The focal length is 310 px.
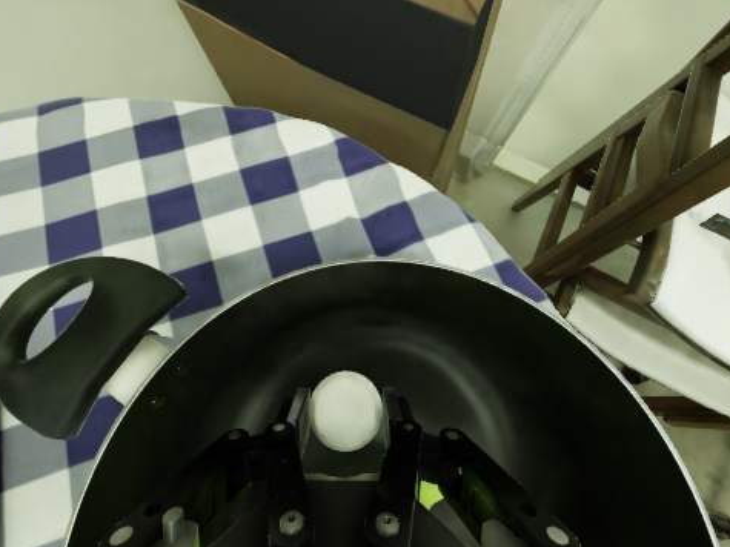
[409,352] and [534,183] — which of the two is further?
[534,183]

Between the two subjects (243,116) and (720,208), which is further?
(720,208)

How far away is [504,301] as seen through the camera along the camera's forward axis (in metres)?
0.154

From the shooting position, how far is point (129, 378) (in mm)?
132

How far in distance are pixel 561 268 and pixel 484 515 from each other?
1.726 ft

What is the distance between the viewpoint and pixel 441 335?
228 millimetres

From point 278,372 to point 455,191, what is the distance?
1058mm

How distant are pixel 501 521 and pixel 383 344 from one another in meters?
0.140

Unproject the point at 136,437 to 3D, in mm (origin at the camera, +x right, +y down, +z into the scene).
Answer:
(-105, 74, 134)

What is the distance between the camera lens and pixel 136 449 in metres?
0.137

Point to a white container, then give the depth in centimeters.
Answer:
(337, 403), 14.3 centimeters

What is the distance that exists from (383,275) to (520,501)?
105 mm

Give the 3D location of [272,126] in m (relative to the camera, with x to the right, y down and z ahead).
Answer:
(-0.090, -0.141, 0.292)

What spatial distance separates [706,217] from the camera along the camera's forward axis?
0.475m

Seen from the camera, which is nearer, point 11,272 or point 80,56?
point 11,272

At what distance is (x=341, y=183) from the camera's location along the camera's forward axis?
0.908 feet

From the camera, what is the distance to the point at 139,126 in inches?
11.30

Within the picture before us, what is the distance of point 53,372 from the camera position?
124mm
